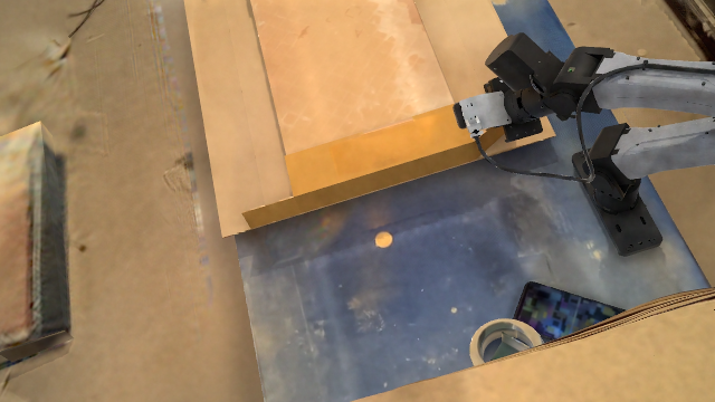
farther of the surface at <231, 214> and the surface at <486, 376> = the surface at <231, 214>
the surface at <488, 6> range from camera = 141 centimetres
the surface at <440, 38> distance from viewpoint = 139 centimetres
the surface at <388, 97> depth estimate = 129 centimetres
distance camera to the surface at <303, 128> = 129 centimetres
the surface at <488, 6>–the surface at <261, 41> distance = 45 centimetres
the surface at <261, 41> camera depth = 141 centimetres
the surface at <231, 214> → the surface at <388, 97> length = 35 centimetres
